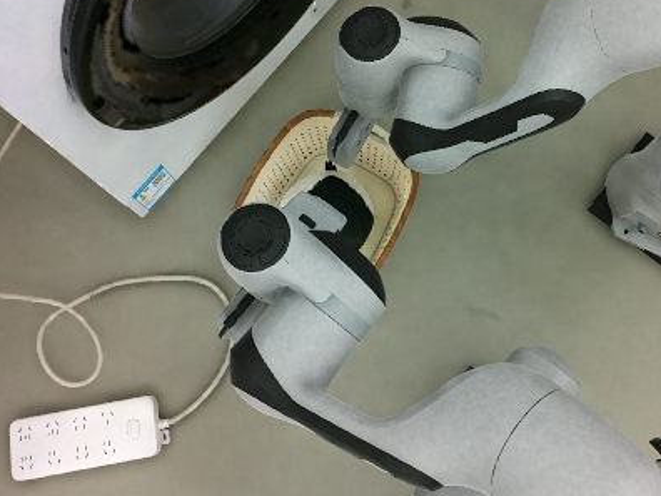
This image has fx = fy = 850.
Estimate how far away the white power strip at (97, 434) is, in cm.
126.2
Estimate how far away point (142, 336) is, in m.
1.37
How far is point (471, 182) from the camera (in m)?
1.44
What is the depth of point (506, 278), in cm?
140.5
